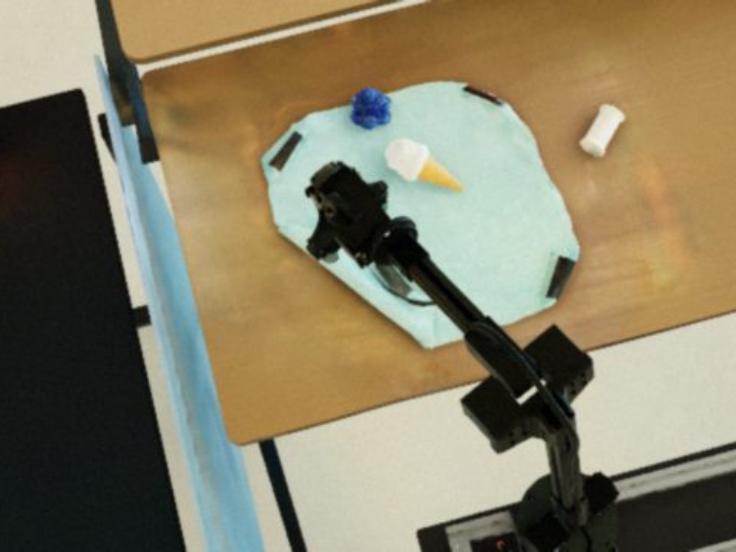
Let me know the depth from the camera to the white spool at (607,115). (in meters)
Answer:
Looking through the camera, the white spool at (607,115) is about 1.53 m away.
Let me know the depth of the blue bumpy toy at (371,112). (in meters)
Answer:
The blue bumpy toy at (371,112) has a depth from the camera of 1.52 m.
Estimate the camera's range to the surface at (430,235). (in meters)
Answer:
The distance from the camera to the surface at (430,235) comes out to 1.51 m.
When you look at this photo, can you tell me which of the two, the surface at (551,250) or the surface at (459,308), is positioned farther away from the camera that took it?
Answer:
Between the surface at (459,308) and the surface at (551,250), the one that lies farther from the camera is the surface at (551,250).
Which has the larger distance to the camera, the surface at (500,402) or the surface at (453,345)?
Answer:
Of the surface at (500,402) and the surface at (453,345), the camera is farther from the surface at (453,345).
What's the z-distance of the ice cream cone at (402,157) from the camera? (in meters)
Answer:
The distance from the camera to the ice cream cone at (402,157) comes out to 1.50 m.
